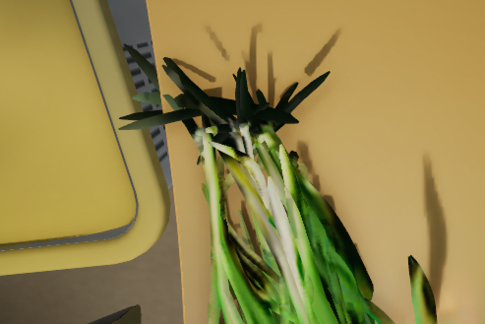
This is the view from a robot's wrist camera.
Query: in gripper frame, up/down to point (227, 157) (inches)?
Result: 0.7 up
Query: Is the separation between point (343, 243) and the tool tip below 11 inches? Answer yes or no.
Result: Yes
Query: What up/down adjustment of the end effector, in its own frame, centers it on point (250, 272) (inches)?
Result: 1.7 down
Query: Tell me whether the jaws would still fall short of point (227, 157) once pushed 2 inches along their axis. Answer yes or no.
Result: Yes
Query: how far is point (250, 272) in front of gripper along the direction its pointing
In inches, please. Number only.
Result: 5.7
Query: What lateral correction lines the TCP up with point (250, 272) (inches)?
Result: 1.5 to the left
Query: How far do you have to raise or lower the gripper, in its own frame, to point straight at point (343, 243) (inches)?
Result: 1.0 down
